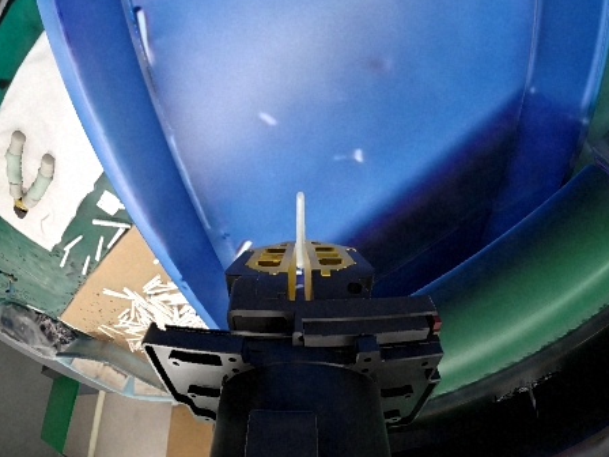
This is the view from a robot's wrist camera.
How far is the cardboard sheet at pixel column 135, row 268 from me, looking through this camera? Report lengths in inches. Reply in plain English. The depth of the cardboard sheet at pixel column 135, row 268 is 14.1 inches.
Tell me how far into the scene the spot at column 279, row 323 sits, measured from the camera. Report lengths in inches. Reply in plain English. The camera is separated from the spot at column 279, row 323 by 4.0 inches.
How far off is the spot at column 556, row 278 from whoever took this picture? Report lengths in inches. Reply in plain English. The camera depth at the spot at column 556, row 278 is 5.8 inches.
